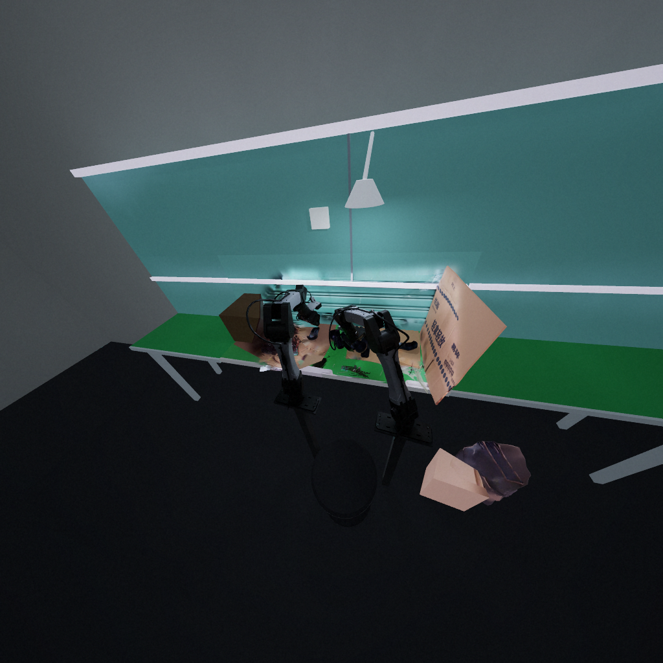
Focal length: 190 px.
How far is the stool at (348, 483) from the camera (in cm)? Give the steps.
Real span ≈ 30.8 cm
Opposite edges: (311, 470), (375, 492)
Span in pixels = √((375 − 311)² + (492 − 470)²) = 68 px
Distance = focal length × real span / span in pixels = 190 × 30.8 / 68 = 86.1 cm
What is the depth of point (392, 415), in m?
0.696
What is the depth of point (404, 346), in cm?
108.9
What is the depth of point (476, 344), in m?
0.609
